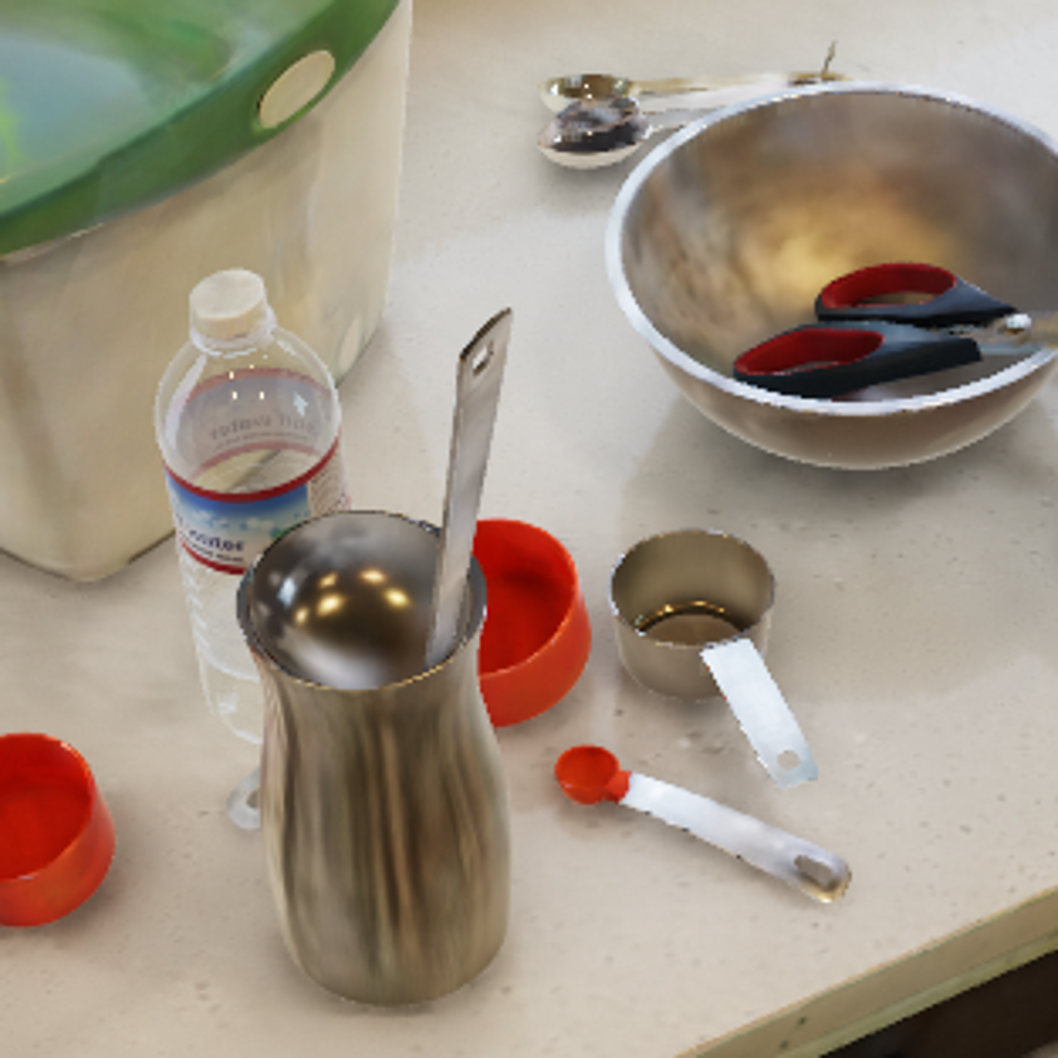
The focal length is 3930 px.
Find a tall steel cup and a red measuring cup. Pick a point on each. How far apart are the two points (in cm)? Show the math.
Tall steel cup: pixel (437, 873), depth ≈ 128.7 cm
Red measuring cup: pixel (35, 867), depth ≈ 138.0 cm
Difference across the image ≈ 14.3 cm
Depth difference = 138.0 - 128.7 = 9.3 cm
Straight-line distance = √(difference across the image² + depth difference²) = √(14.3² + 9.3²) = 17.1 cm
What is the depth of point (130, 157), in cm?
134.4
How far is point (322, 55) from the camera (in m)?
1.401
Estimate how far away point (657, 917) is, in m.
1.358
